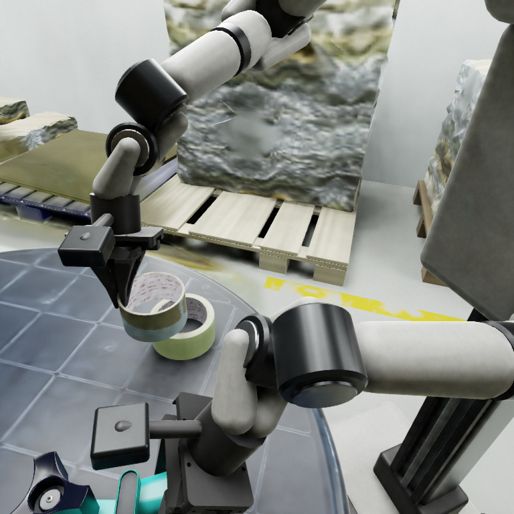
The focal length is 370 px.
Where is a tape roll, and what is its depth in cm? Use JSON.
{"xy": [166, 322], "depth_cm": 46.2}
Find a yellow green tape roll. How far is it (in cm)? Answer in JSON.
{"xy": [180, 351], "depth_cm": 53.2}
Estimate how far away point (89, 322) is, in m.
0.60
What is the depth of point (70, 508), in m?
0.34
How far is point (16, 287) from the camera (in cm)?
66.1
